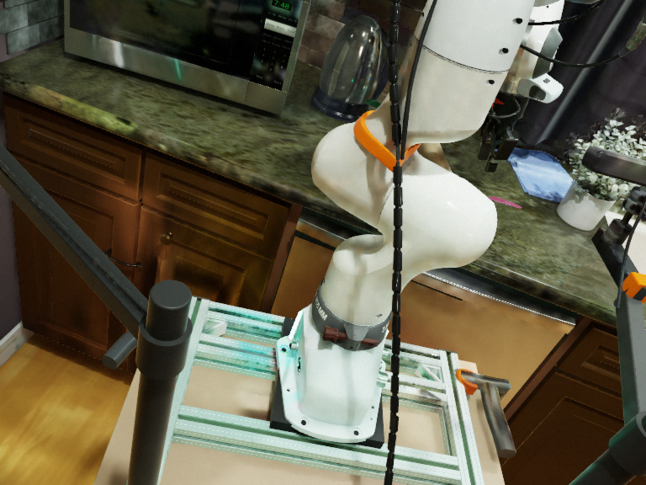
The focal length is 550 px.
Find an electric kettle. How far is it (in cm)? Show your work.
Pixel: (363, 75)
Edges: (335, 111), (378, 25)
Apparent span = √((378 − 335)² + (111 − 25)²) = 96 px
Physical span ≈ 21.9 cm
Distance from the camera = focal length × physical span / apparent span = 550 × 21.9 / 96 = 125.5 cm
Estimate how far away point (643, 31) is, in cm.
68.2
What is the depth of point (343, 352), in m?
0.789
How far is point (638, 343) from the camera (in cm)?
61.9
